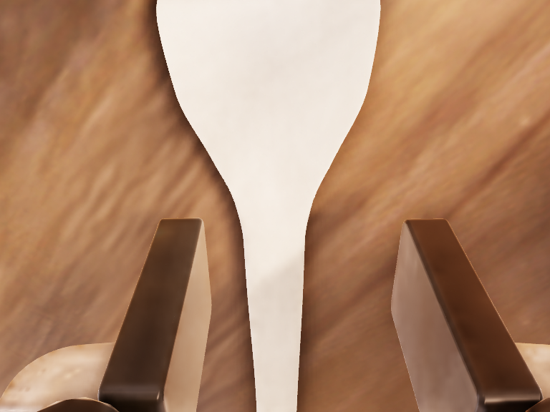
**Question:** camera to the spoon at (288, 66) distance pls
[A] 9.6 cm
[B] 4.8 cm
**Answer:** [A] 9.6 cm

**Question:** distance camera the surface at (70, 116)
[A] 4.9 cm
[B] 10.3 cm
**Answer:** [B] 10.3 cm

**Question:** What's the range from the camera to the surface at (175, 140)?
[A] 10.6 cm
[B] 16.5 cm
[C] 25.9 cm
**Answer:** [A] 10.6 cm

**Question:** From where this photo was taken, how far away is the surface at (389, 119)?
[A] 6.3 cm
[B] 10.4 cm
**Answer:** [B] 10.4 cm

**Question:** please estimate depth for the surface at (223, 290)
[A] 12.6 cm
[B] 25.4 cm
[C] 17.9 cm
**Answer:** [A] 12.6 cm

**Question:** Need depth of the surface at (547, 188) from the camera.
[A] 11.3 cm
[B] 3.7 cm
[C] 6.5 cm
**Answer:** [A] 11.3 cm

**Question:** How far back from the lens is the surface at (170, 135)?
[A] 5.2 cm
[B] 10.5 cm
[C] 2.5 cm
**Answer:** [B] 10.5 cm

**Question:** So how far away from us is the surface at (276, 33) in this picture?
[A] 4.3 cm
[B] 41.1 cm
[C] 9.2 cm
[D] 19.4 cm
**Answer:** [C] 9.2 cm

